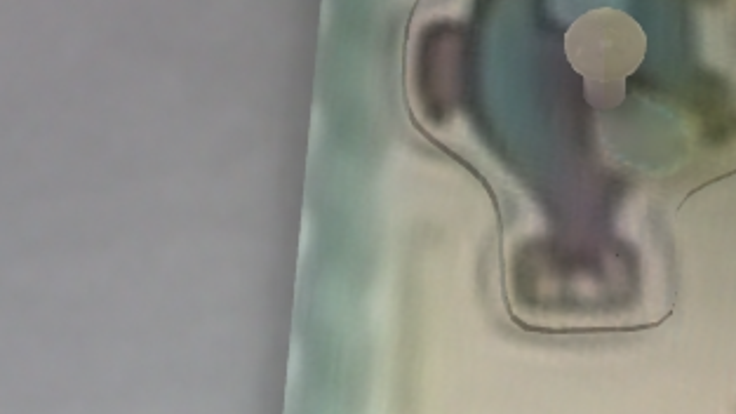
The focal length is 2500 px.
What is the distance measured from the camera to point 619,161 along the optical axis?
300 mm

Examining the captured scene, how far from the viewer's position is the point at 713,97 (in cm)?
30.5

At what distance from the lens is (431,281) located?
29.1 centimetres

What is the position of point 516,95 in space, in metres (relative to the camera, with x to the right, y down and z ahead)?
(0.018, -0.014, 0.308)

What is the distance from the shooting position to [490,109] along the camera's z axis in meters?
0.307

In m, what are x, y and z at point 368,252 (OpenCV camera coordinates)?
(0.000, 0.005, 0.294)

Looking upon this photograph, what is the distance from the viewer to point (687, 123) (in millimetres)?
303

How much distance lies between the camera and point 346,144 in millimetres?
305

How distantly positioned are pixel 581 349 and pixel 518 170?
0.027m

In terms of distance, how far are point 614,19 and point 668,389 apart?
47 millimetres

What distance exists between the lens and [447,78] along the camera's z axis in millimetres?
310

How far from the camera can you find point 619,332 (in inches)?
11.21

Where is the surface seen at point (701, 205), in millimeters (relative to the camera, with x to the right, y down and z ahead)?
(40, 0, 295)

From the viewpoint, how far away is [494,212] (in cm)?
30.1

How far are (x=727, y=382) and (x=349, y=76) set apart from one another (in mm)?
64
